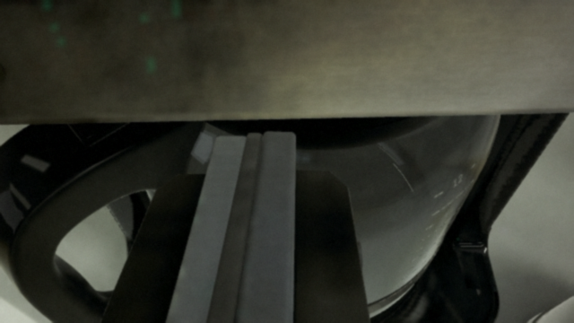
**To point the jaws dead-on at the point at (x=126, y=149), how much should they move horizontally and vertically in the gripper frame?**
Left: 3.9 cm, down: 2.3 cm.

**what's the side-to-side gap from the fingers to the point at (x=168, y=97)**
Left: 1.9 cm.

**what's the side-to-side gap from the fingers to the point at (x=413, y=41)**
Right: 2.6 cm.

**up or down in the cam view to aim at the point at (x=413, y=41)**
Up.

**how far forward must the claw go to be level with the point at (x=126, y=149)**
5.5 cm.

